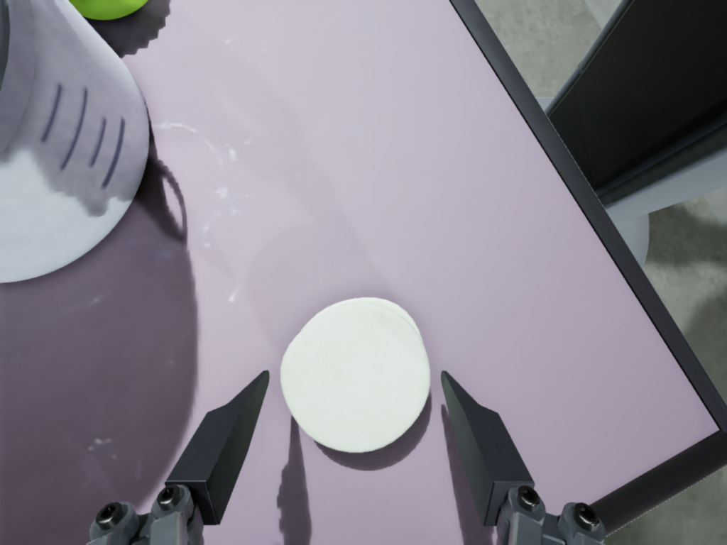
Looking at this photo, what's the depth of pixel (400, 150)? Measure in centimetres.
about 19.1cm
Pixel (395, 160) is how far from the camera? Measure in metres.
about 0.190m
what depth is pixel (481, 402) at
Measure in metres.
about 0.176m
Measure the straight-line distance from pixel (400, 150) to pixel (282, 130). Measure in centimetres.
about 7.5cm
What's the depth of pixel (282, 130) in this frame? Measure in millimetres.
about 192mm
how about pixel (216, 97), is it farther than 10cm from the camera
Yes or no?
yes
